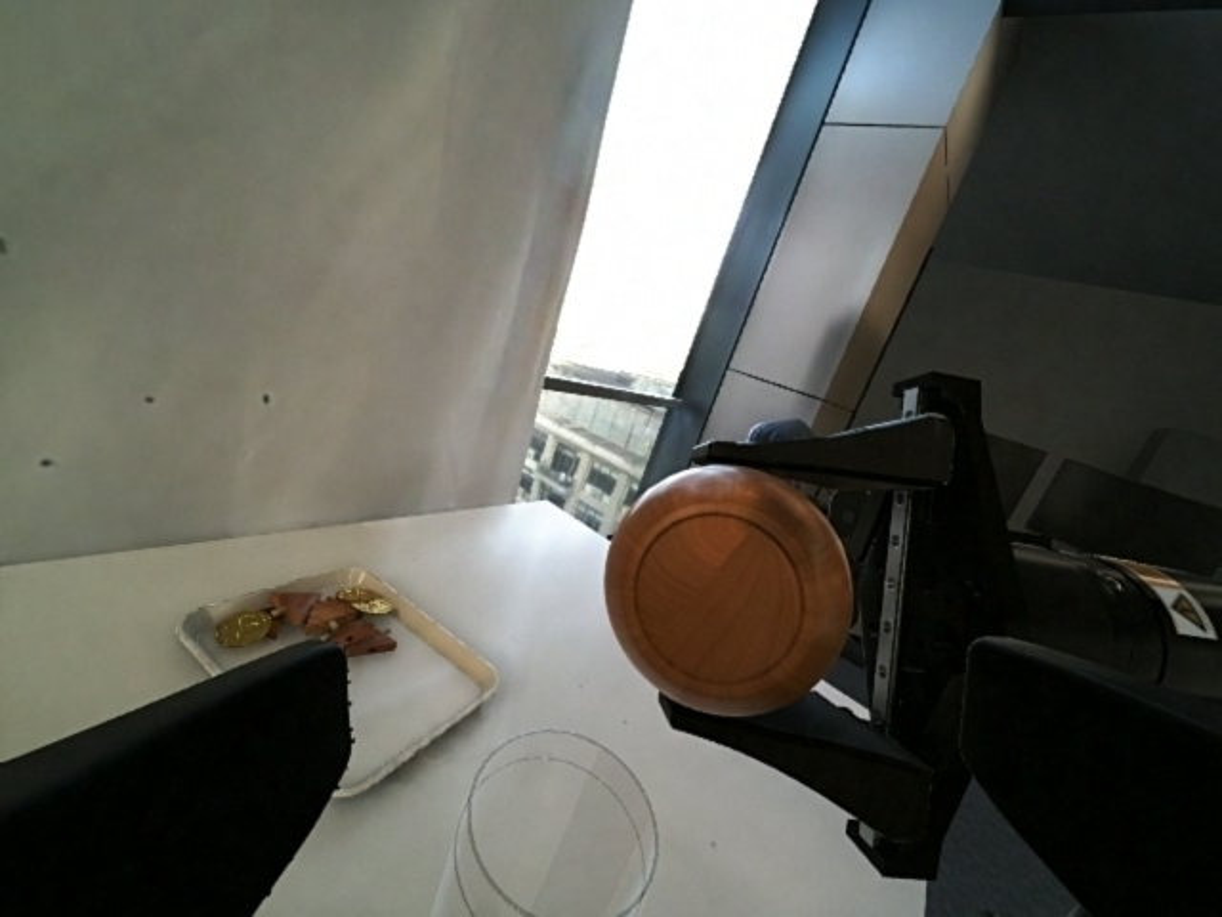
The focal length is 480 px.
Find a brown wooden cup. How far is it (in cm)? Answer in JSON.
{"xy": [707, 625], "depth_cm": 12.7}
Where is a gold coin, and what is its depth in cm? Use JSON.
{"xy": [243, 621], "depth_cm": 42.8}
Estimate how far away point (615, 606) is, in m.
0.138
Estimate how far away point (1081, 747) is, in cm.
5.9
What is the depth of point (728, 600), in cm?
12.6
